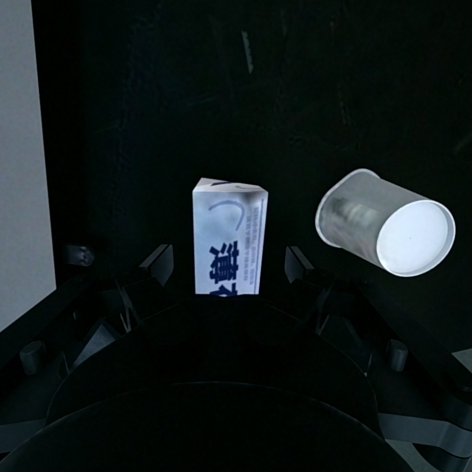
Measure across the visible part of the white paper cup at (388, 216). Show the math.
Real size ~ 6.0 cm
Edge pixels: (368, 261), (403, 187)
Size in pixels = sqrt((403 - 368)**2 + (261 - 187)**2) = 82 px
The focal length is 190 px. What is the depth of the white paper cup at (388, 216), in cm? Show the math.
Depth = focal length * real size / size in pixels = 190 * 6.0 / 82 = 13.9 cm
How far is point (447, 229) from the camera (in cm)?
13.6
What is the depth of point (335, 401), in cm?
4.6
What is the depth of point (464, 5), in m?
0.16
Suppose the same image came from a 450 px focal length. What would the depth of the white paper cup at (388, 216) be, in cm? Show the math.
Depth = focal length * real size / size in pixels = 450 * 6.0 / 82 = 32.9 cm
